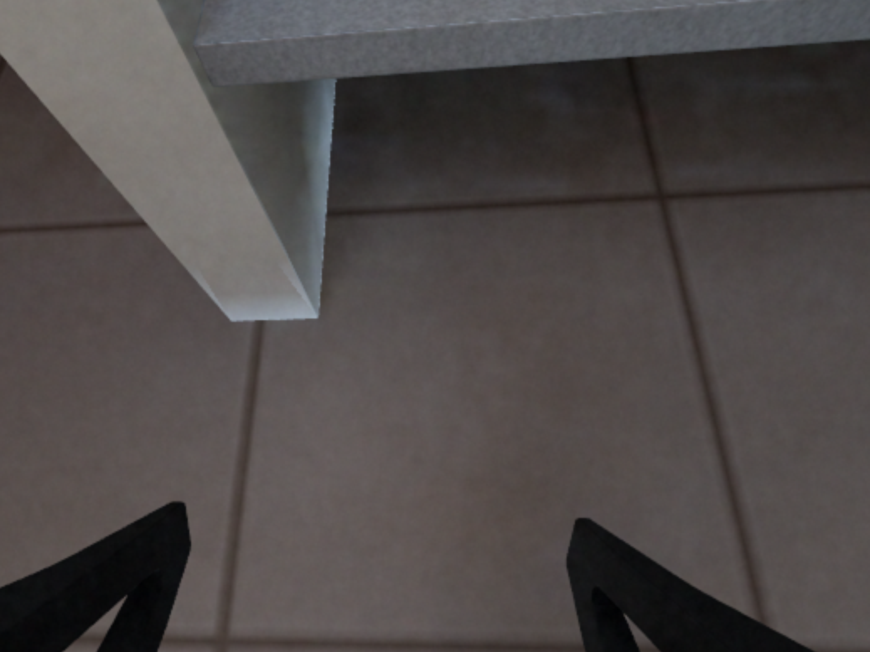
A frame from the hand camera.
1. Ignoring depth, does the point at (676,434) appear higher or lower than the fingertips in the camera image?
higher
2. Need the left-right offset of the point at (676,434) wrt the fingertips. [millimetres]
244 mm right
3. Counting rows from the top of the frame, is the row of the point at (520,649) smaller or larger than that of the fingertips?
larger
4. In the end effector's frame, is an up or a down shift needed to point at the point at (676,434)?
down
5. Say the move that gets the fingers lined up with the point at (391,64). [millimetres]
0 mm right / 118 mm up
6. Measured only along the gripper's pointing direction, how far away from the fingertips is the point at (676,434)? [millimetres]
about 283 mm
